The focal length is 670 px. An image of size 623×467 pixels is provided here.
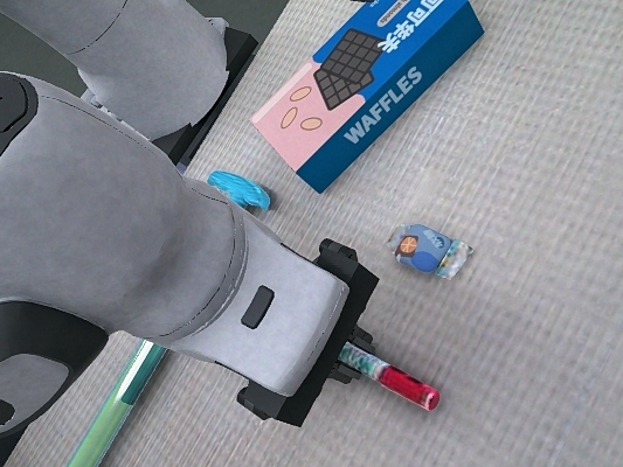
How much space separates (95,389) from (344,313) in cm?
41.6

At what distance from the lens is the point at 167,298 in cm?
31.7

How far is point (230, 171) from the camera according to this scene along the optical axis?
706 mm

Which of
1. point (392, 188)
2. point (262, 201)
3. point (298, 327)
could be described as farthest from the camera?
point (262, 201)

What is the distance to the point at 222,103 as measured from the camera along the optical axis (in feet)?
2.503

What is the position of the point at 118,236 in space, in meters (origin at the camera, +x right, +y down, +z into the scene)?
(-0.079, 0.001, 0.278)

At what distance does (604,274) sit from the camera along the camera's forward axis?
45.9cm

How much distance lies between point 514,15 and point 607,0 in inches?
3.02

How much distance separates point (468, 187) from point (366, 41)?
172mm

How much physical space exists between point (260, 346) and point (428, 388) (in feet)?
0.637

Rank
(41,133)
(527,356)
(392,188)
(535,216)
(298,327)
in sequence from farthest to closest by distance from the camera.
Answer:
(392,188) > (535,216) > (527,356) > (298,327) > (41,133)

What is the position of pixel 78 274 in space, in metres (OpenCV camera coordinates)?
(-0.095, 0.017, 0.278)

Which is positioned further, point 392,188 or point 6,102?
point 392,188

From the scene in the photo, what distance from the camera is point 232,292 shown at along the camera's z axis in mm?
335

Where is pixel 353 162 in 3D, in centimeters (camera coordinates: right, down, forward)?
(3.9, -6.5, 62.1)

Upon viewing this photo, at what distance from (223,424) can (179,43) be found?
1.293ft

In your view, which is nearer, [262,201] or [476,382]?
[476,382]

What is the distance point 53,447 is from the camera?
2.217 ft

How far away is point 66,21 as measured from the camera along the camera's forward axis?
635 mm

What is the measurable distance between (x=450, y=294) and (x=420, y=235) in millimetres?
56

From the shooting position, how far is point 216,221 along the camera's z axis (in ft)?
1.084

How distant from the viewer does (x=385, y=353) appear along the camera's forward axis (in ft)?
1.719

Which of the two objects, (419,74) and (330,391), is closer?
(330,391)
